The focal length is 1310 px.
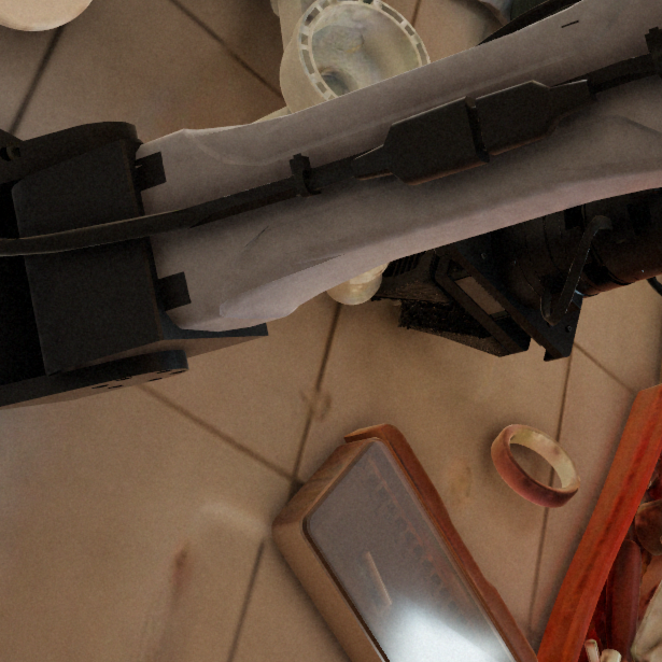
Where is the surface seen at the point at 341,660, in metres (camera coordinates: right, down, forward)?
(0.006, 0.168, 0.669)

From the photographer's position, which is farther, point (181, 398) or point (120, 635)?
point (181, 398)

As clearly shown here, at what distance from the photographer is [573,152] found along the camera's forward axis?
34.8 cm

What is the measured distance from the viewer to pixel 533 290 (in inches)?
25.68

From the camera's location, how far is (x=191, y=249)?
0.41 meters

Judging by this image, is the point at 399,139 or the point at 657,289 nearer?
the point at 399,139

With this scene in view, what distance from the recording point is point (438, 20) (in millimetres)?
850

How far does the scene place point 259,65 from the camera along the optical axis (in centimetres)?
72.1

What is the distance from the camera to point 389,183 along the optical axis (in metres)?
0.37

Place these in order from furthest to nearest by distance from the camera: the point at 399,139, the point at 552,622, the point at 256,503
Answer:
1. the point at 552,622
2. the point at 256,503
3. the point at 399,139

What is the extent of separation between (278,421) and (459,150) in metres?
0.34

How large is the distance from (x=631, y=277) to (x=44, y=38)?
0.30 m

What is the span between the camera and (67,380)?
0.44m

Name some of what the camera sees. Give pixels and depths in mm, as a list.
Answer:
- mottled tape ring (503, 467): 768 mm

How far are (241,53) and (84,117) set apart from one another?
121 millimetres

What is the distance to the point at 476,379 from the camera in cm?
79.6

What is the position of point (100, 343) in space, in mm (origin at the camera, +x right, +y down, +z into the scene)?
(-74, 4, 421)
